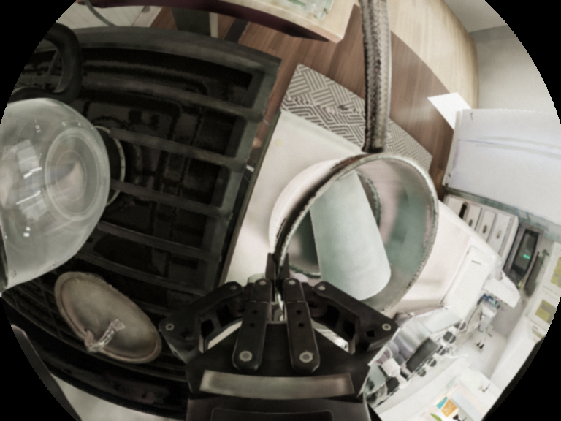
> Estimate depth: the pan lid near (114, 327).
about 17.4 cm
> Distance from camera: which is greater, the dish rack near (406, 344) or the stove grate near (222, 212)?
the dish rack
> What depth would a depth sensor at the camera report for the spot at pixel (324, 306)?
about 11.7 cm
